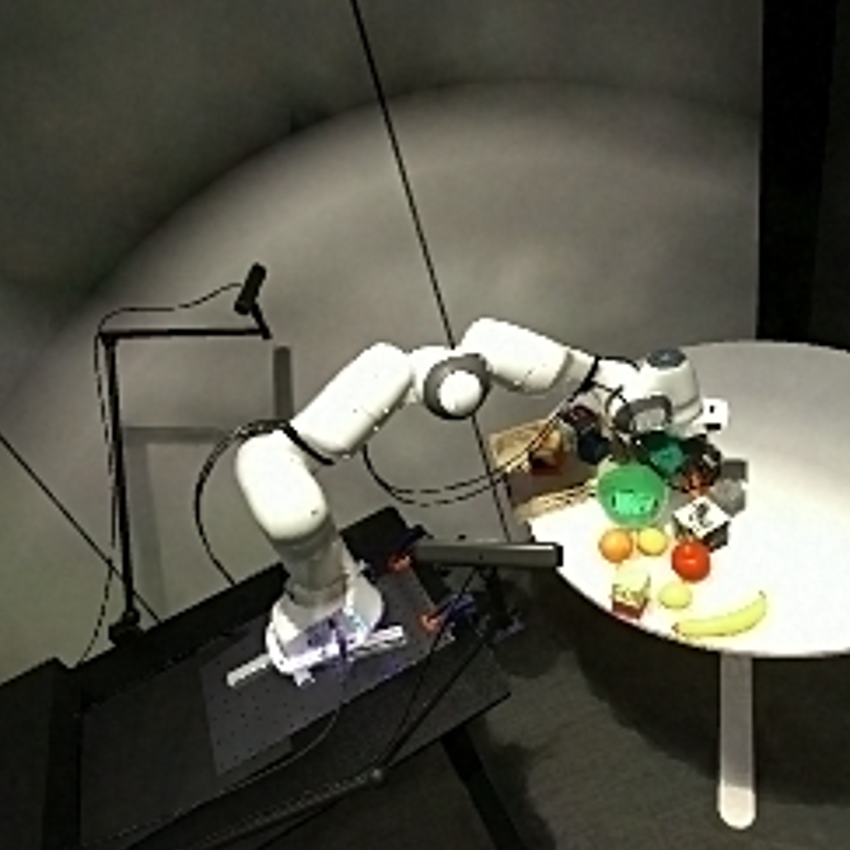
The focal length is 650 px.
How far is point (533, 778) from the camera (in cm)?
176.9
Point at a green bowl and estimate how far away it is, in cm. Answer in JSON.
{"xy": [648, 477], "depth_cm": 142.1}
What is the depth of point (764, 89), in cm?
171.6
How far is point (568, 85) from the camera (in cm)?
159.8
